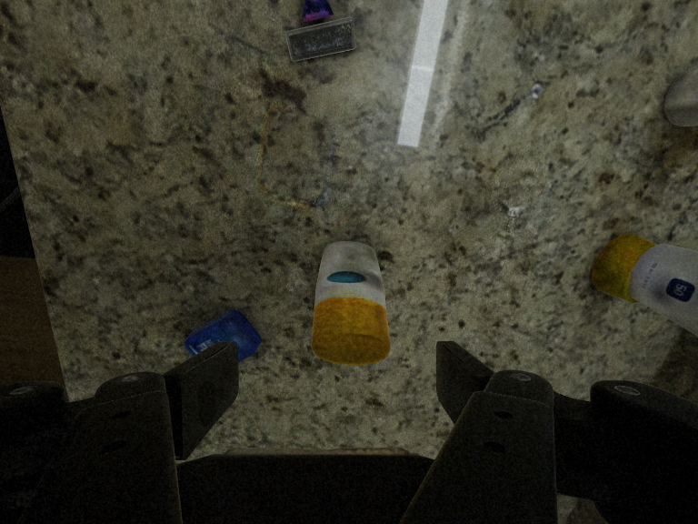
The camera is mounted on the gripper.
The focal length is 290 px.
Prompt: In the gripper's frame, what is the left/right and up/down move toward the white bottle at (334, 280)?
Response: 0.3 centimeters to the left / 3.0 centimeters up

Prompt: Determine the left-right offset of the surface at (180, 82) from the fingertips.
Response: 10.5 centimeters to the left

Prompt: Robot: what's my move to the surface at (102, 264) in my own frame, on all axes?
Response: 19.2 centimeters to the left / 3.9 centimeters up / 11.3 centimeters forward

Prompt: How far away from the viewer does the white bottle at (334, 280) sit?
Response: 16.4 centimeters

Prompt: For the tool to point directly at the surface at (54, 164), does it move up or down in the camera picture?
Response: up

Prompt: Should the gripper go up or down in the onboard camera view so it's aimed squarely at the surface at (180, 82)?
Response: up

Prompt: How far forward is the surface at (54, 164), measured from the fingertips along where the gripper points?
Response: 8.7 centimeters

